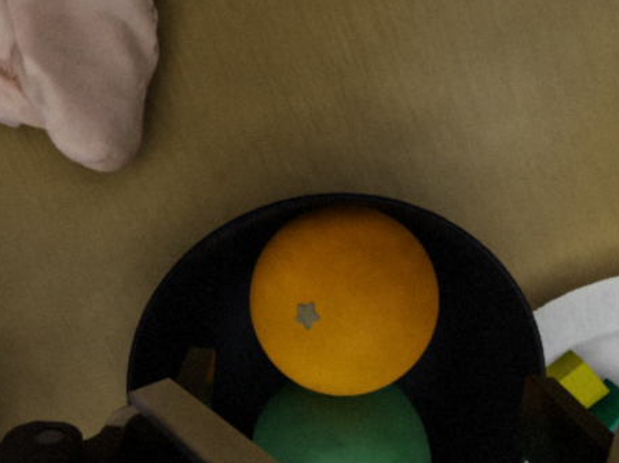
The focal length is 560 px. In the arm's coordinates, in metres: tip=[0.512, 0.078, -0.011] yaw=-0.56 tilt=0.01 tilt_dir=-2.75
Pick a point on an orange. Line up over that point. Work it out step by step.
Orange: pixel (358, 313)
Where the gripper would land: (347, 334)
Error right in the picture ≈ 0.003 m
Error up in the picture ≈ 0.009 m
Picture right, in the arm's axes = (cos(yaw), sin(yaw)) = (cos(-0.56), sin(-0.56)) = (0.847, -0.531)
Picture up, in the arm's axes = (-sin(yaw), cos(yaw)) = (0.531, 0.847)
Move = error right × picture right + error up × picture up = 0.003 × (0.847, -0.531) + 0.009 × (0.531, 0.847) = (0.007, 0.006) m
Goal = tip + move = (0.512, 0.078) + (0.007, 0.006) = (0.519, 0.084) m
Length of the move = √(0.007² + 0.006²) = 0.009 m
Lined up before the move (within 0.02 m)? 0.009 < 0.02, so yes
